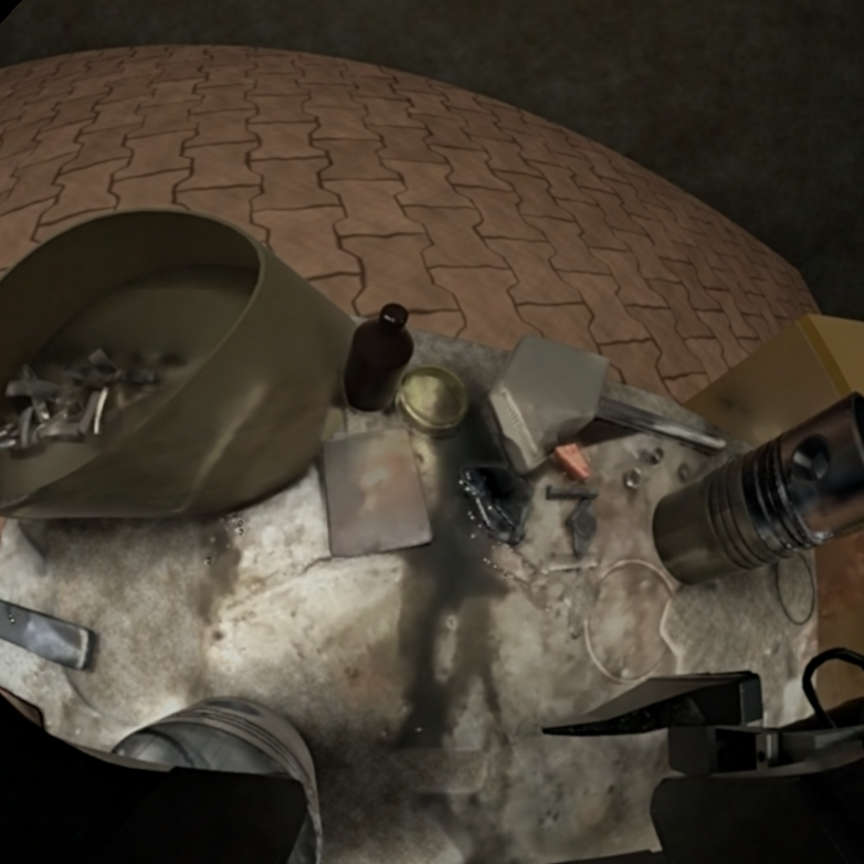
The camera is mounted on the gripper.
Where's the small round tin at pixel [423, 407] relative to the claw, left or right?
Left
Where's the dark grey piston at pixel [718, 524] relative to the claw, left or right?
Right
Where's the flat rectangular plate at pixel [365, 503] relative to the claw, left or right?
Left
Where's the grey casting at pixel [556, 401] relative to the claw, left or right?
Right
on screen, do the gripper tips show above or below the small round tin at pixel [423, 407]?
Below
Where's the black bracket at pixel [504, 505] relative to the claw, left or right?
Right
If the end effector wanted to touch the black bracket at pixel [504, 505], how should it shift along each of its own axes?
0.020 m right / 0.016 m up / 0.294 m forward
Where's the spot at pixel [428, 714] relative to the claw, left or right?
Left
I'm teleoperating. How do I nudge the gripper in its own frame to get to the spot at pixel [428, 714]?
0.038 m left / 0.126 m down / 0.201 m forward
